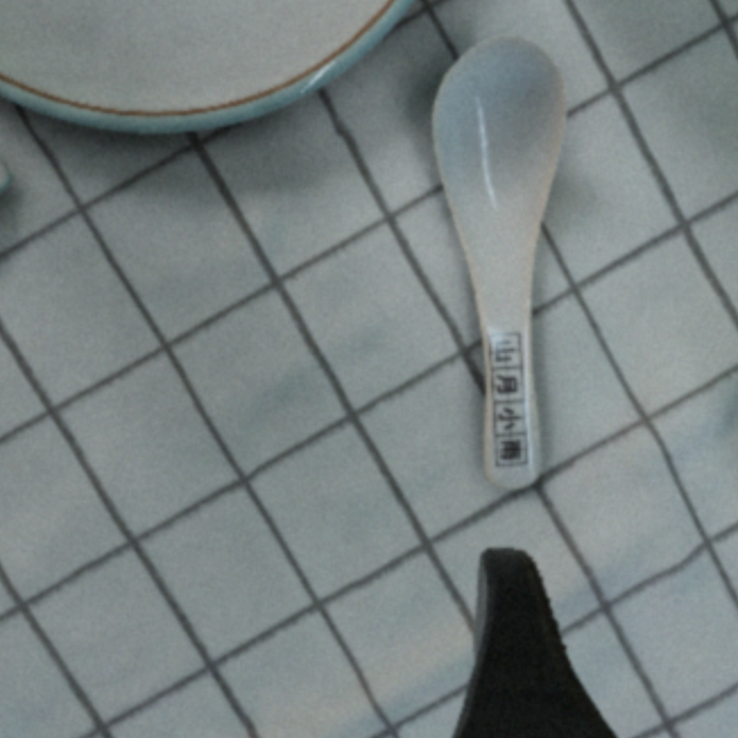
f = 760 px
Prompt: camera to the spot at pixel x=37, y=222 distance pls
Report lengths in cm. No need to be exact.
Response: I'd say 22 cm.

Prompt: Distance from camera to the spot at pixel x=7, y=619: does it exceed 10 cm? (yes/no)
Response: Yes.

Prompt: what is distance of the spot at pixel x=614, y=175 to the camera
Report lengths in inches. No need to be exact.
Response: 9 in.

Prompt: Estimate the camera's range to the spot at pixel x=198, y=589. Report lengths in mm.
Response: Looks like 236 mm.

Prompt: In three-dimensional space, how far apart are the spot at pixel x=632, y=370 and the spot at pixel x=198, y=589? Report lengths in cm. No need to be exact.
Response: It comes to 15 cm.

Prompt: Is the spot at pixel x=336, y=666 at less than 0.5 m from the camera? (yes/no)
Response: Yes.

